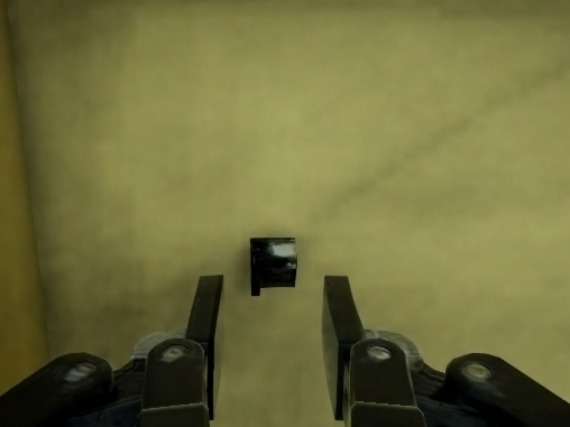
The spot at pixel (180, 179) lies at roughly 18.6 centimeters from the camera.
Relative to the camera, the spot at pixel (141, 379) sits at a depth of 11.0 centimeters.
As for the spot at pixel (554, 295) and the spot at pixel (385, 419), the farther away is the spot at pixel (554, 295).
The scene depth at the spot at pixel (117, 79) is 17.1 centimeters.
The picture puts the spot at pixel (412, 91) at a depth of 17.7 centimeters.
